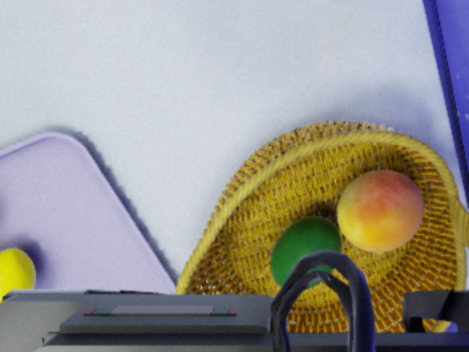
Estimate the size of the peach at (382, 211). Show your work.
Real size: about 7.2 cm
Edges: (337, 211), (423, 211)
Size in the image = 423 - 337 = 86 px
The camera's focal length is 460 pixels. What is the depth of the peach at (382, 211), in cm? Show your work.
Distance from the camera = focal length * real size / size in the image = 460 * 7.2 / 86 = 38.5 cm
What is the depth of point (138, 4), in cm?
35.2
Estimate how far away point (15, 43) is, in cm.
35.0
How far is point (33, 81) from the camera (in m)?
0.363
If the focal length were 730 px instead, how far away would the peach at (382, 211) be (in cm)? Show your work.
Distance from the camera = focal length * real size / size in the image = 730 * 7.2 / 86 = 61.1 cm
